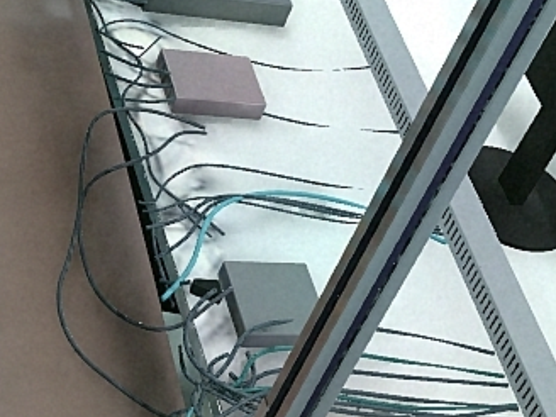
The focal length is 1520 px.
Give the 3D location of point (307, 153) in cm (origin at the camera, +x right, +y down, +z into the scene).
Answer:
(4.0, -7.4, 203.3)

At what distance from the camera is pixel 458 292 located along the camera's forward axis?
193.5cm

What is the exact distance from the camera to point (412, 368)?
5.931 feet

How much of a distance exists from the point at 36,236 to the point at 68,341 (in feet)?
0.509

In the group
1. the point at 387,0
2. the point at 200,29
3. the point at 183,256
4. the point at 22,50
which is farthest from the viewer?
the point at 387,0

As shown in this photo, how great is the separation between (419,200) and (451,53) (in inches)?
4.69

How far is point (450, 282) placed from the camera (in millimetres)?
1943

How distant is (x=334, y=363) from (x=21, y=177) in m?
0.661

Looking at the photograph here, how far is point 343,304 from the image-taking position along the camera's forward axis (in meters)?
1.209

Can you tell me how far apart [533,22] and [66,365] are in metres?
0.768

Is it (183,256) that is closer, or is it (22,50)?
(183,256)

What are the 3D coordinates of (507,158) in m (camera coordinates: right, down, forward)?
(0.328, -0.071, 2.164)

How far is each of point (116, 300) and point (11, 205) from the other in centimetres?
17.3

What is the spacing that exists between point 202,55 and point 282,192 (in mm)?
250

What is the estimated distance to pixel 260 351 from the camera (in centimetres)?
169.6

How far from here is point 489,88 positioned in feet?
3.494

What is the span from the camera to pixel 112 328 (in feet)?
5.501

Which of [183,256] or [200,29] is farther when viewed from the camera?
[200,29]

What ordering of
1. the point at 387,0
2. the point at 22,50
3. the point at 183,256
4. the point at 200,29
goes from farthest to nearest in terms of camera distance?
the point at 387,0 → the point at 200,29 → the point at 22,50 → the point at 183,256

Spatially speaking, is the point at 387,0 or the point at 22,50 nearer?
the point at 22,50

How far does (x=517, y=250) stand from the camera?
6.687 ft

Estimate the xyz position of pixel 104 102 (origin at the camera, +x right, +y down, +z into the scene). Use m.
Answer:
(-0.220, -0.134, 1.935)

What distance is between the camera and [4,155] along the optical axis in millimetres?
1815
